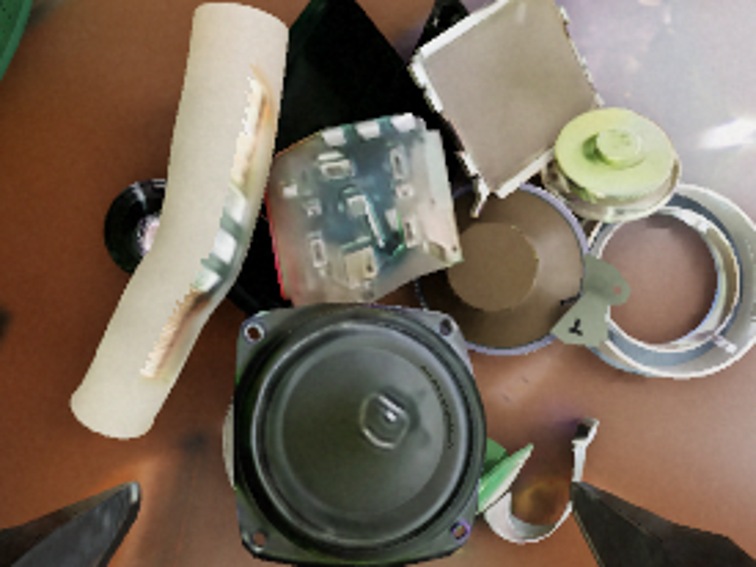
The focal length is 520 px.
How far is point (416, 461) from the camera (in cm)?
16.7
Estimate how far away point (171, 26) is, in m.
0.230
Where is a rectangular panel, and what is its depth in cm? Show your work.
Pixel: (523, 56)
Edges: (475, 11), (541, 167)
Size in pixels = √((541 - 475)² + (167 - 11)²) = 169 px
True size ≈ 6.7 cm
Depth = focal length × true size / size in pixels = 520 × 6.7 / 169 = 20.6 cm
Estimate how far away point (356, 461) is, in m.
0.167
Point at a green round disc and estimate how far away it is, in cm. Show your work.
Pixel: (617, 166)
Edges: (558, 136), (670, 196)
Size in pixels = √((670 - 558)² + (196 - 136)²) = 127 px
True size ≈ 4.8 cm
Depth = focal length × true size / size in pixels = 520 × 4.8 / 127 = 19.7 cm
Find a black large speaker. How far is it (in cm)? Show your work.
Pixel: (312, 422)
Edges: (233, 436), (485, 436)
Size in pixels = 485 - 233 = 252 px
True size ≈ 8.0 cm
Depth = focal length × true size / size in pixels = 520 × 8.0 / 252 = 16.5 cm
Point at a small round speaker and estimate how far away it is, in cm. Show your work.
Pixel: (504, 287)
Edges: (459, 245), (610, 321)
Size in pixels = √((610 - 459)² + (321 - 245)²) = 169 px
True size ≈ 6.1 cm
Depth = focal length × true size / size in pixels = 520 × 6.1 / 169 = 18.8 cm
